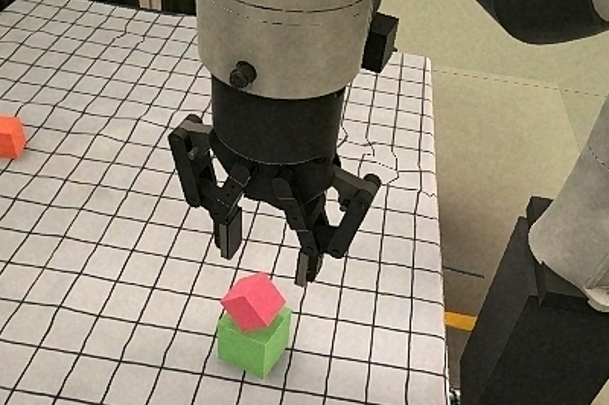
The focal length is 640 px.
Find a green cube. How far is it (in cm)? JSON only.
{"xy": [238, 350], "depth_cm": 58.2}
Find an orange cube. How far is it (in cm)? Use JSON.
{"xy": [11, 133], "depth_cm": 75.9}
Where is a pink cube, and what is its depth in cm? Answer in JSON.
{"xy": [259, 311], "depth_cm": 54.2}
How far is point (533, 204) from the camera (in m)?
0.800
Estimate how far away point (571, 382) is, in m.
0.816
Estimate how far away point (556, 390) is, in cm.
83.0
